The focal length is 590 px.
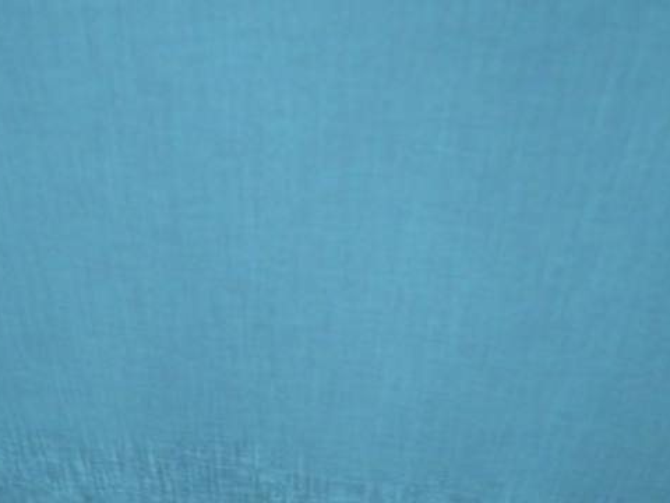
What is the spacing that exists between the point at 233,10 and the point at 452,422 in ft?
0.599

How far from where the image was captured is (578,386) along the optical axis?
0.238 metres

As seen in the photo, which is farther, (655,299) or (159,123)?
(655,299)

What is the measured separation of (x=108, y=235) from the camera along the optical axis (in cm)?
21.9

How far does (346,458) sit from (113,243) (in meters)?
0.141

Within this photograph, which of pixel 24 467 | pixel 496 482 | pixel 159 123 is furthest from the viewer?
pixel 24 467

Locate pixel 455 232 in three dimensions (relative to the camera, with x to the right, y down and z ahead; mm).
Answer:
(42, -7, 209)

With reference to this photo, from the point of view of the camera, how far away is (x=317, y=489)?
280 mm

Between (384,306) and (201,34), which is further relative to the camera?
(384,306)

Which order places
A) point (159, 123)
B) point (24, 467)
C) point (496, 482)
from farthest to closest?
1. point (24, 467)
2. point (496, 482)
3. point (159, 123)

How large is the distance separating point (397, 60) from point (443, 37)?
0.015m

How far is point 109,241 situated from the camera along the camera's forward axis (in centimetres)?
22.0

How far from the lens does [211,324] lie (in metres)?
0.237

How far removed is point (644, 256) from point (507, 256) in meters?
0.045

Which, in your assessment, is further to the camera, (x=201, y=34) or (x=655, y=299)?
(x=655, y=299)

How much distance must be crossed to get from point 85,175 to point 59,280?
0.165 ft

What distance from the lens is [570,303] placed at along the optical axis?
22.0 cm

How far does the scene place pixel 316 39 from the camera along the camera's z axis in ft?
0.592

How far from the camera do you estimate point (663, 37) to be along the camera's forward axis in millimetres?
175

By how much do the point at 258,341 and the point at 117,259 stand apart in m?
0.065

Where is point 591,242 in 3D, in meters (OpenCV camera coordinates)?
(0.087, -0.003, 0.208)

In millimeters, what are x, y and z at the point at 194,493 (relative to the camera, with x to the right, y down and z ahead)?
(-70, 121, 289)

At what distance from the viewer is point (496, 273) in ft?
0.709
